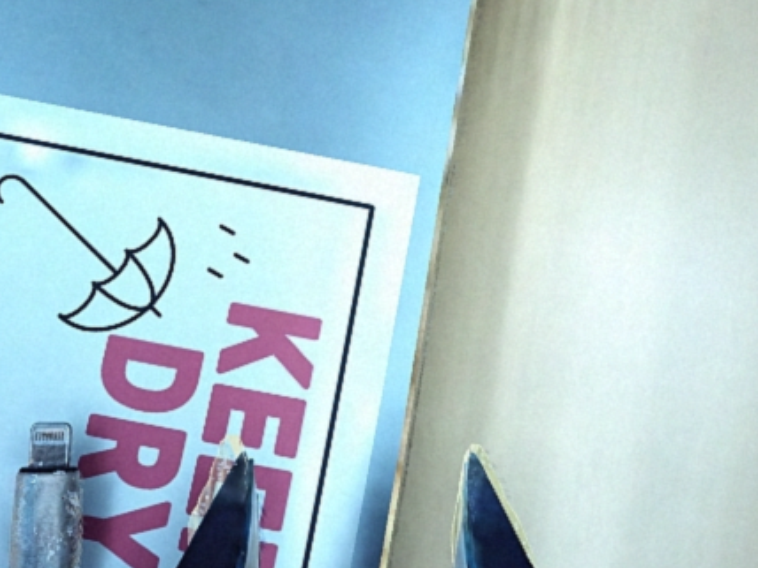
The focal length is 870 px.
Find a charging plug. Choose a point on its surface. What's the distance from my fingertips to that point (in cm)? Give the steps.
Where the fingertips would meet: at (351, 480), depth ≈ 12.6 cm
Charging plug: at (50, 528), depth ≈ 13.9 cm
Forward = object depth − fingertip depth = 13.9 − 12.6 = 1.3 cm
Right of the fingertips ≈ -4.8 cm
Down from the fingertips ≈ 1.1 cm
Distance = √(forward² + right² + down²) = √(1.3² + (-4.8)² + 1.1²) = 5.1 cm
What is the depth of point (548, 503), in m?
0.17
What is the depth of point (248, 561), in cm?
11.1
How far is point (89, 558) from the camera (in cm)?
14.5
